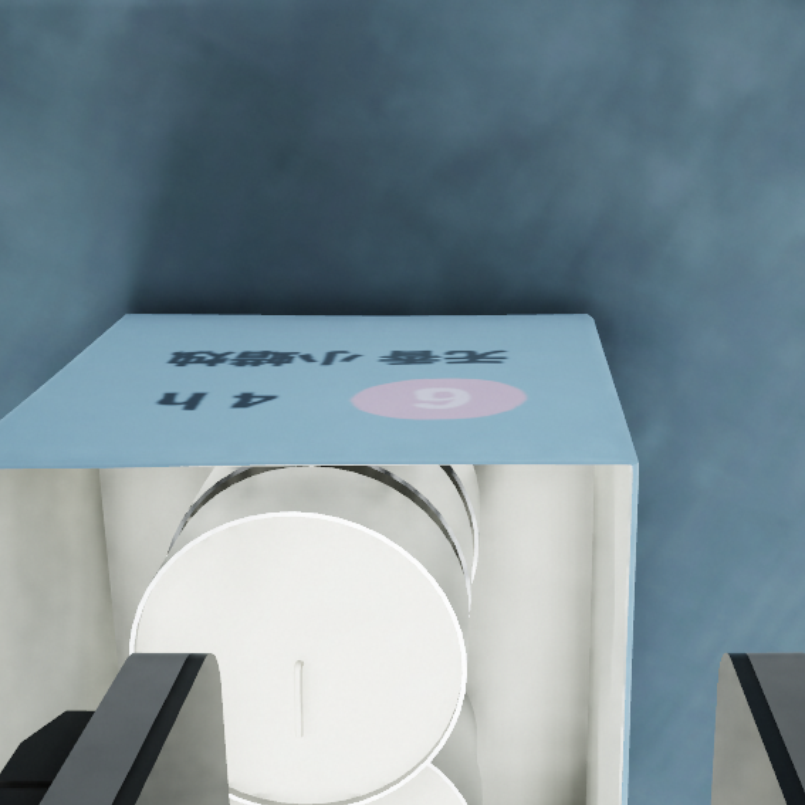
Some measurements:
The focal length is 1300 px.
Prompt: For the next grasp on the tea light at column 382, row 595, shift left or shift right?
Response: Left.

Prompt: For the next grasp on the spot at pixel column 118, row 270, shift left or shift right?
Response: Left.

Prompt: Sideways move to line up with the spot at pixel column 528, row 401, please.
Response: 0.6 cm right.

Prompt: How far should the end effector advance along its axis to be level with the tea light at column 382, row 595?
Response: 3.5 cm.

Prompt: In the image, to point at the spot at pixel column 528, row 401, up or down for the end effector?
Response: Up.

